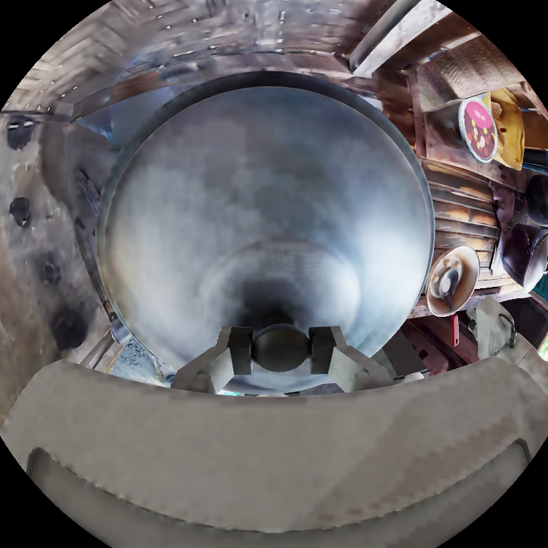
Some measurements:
Need the closer of the dark grey tub seen at x=439, y=122 and the metal pot seen at x=513, y=252 to the camera. dark grey tub
In three-dimensional space, how far apart are the metal spoon seen at x=450, y=274 and the dark purple cloth seen at x=501, y=207? Measure in inches. 11.0
distance the beige bowl seen at x=470, y=283 and the dark grey tub seen at x=439, y=122
Measure in inches. 16.3
depth of point x=180, y=161
Measure in inches. 3.3
Next, the distance between point x=180, y=161 and the grey metal pan lid seen at x=268, y=242. Measure in inches. 2.2
How far away does the dark purple cloth seen at x=501, y=207 sit from the point where this was shot? Measure in inches. 14.1
Length of the straight line joining point x=165, y=278 and the metal pot seen at x=513, y=252? Measure in inches. 32.0
So how far away from us is point x=332, y=319 in this picture? Measure in inches. 4.5
